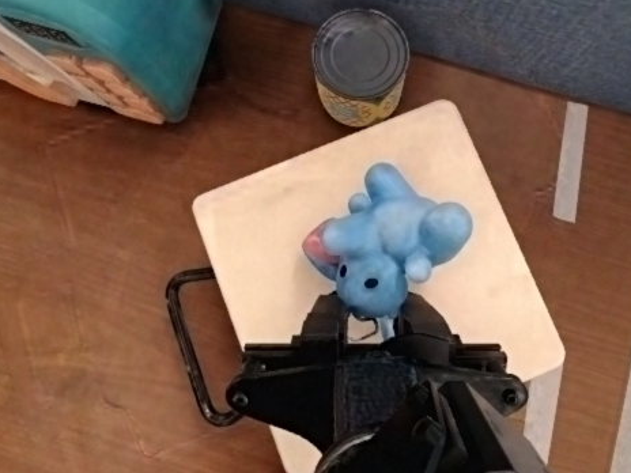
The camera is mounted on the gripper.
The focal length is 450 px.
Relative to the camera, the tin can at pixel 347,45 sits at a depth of 29.4 cm.
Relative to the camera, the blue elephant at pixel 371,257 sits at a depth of 18.8 cm.
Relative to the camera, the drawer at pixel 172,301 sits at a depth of 29.7 cm.
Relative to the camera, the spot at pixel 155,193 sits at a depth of 34.8 cm.
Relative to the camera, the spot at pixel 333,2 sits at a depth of 31.9 cm.
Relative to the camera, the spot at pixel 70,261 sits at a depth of 34.8 cm.
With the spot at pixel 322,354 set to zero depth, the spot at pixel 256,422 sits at 15.8 cm.
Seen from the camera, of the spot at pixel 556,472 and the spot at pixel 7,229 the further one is the spot at pixel 7,229.
